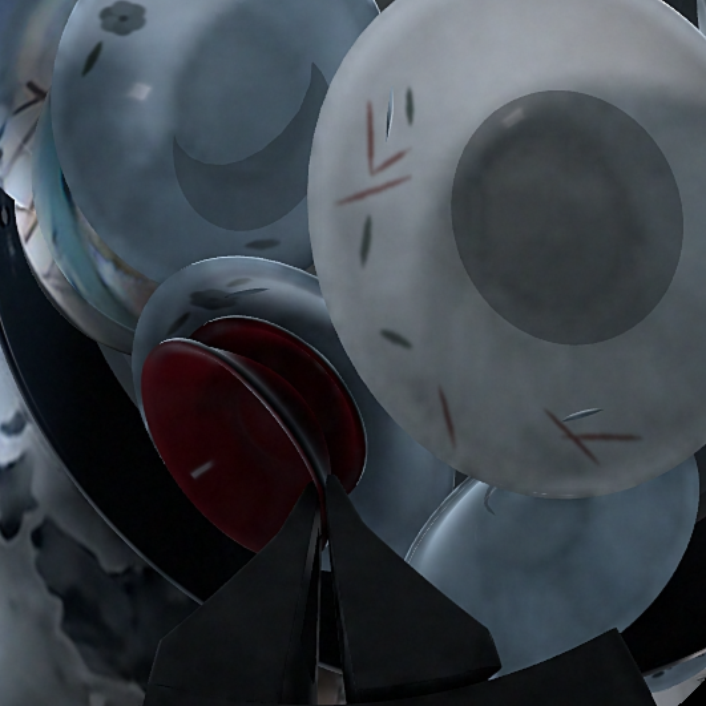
How far off is the off-white bowl located at (x=485, y=44) from whoever took this picture? Answer: It's roughly 0.07 m from the lens.
I'm trying to figure out how much farther back the point at (x=194, y=573) is than the point at (x=601, y=84). Any idea? Answer: Looks like 0.10 m.
What's the distance between the point at (x=126, y=182) and the off-white bowl located at (x=485, y=44)? Answer: Approximately 0.16 m.
Which is the more distant of the point at (x=536, y=512) and the point at (x=65, y=479)? Answer: Looks like the point at (x=65, y=479).
Distance of the point at (x=271, y=426) from the lens? Answer: The depth is 0.14 m.
What distance is the point at (x=126, y=182) from the camera at? Answer: Maybe 0.13 m.
Give me the depth of the point at (x=25, y=250). Answer: I'd say 0.14 m.
